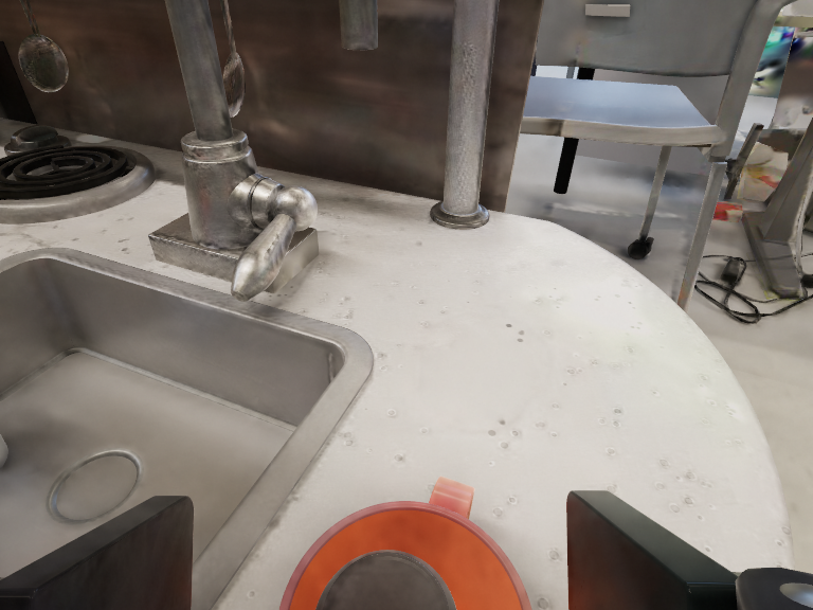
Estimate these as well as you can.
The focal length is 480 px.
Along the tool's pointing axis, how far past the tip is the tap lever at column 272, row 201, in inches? Roughly 6.4 inches.
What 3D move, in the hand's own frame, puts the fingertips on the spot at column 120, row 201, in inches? Left: 8.4 inches, then up: 6.0 inches, then forward: 10.3 inches.
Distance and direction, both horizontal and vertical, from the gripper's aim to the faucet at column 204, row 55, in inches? Left: 3.7 inches, then up: 7.1 inches.
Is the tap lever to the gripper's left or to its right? Left.
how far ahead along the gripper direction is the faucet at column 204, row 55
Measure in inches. Roughly 4.9 inches.
